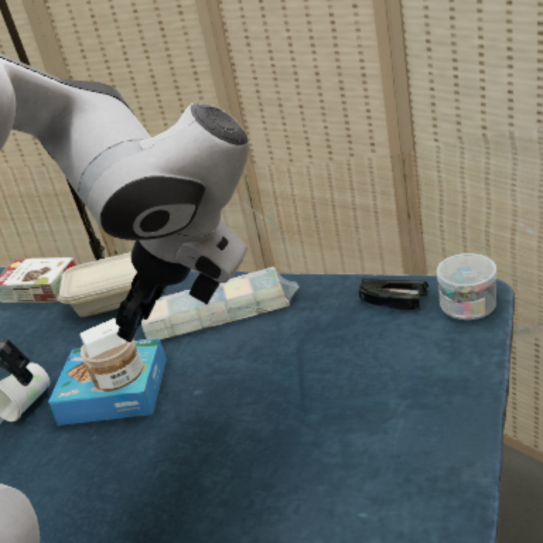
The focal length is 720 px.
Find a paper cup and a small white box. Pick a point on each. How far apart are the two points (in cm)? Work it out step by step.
Paper cup: pixel (33, 388), depth: about 119.9 cm
Small white box: pixel (98, 340), depth: about 110.3 cm
Offset in the image plane: about 16.1 cm
Depth offset = 119.9 - 110.3 = 9.6 cm
Distance = sqrt(offset in the image plane^2 + depth offset^2) = sqrt(16.1^2 + 9.6^2) = 18.7 cm
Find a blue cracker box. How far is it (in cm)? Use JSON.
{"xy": [69, 398], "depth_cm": 114.2}
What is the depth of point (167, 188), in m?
0.708
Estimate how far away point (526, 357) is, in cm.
169.2
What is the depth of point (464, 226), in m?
1.624
